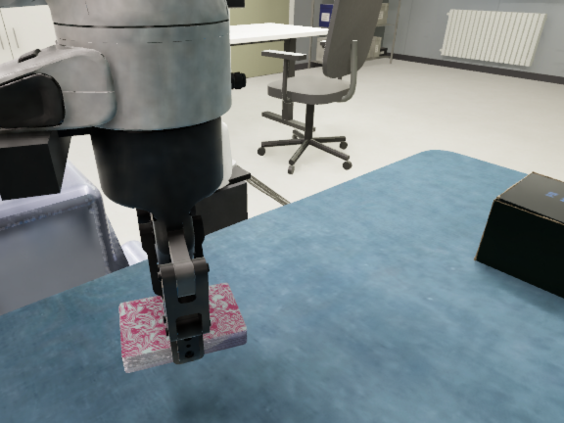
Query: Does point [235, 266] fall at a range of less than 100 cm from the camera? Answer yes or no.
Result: Yes.
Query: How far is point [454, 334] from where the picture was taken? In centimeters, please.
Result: 41.5
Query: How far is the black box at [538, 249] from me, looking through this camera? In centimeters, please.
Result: 46.7
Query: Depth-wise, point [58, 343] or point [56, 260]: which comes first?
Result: point [58, 343]
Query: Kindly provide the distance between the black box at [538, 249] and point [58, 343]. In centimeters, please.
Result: 50.7
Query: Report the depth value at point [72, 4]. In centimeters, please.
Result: 17.3
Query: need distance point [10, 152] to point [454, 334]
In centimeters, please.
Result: 40.3
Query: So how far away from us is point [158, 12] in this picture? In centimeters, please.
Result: 17.3
